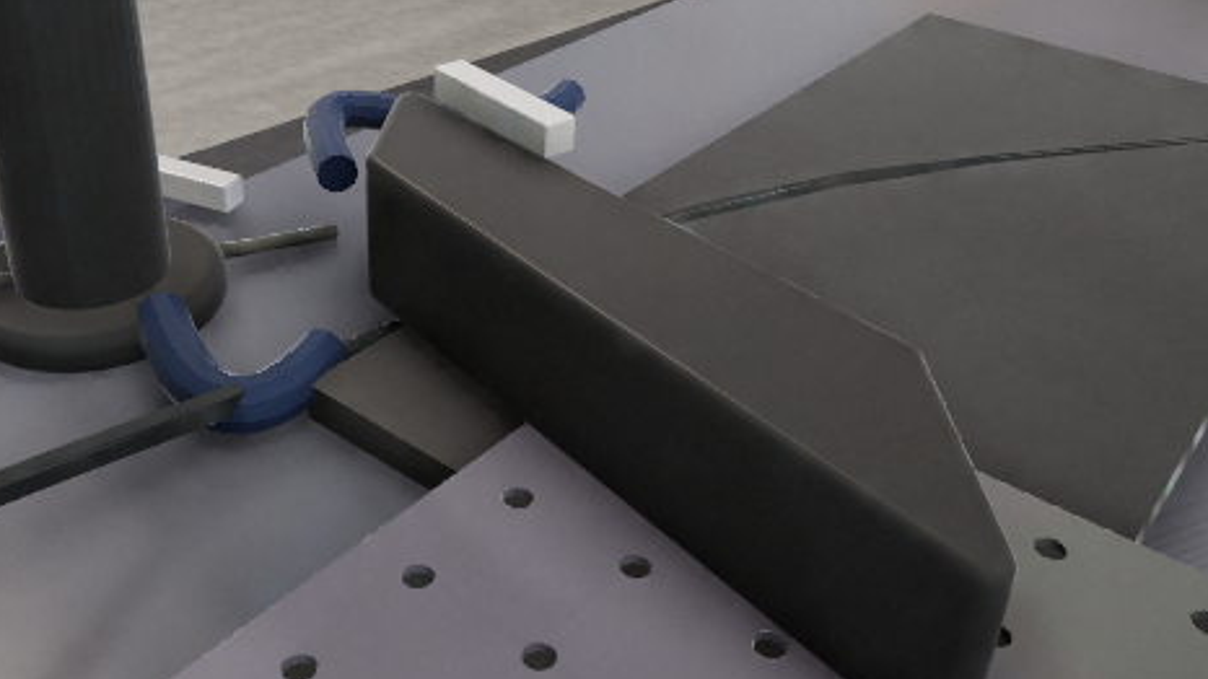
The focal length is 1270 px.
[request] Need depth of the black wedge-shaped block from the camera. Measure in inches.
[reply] 7.1 inches
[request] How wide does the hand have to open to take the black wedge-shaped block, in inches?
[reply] 1.9 inches
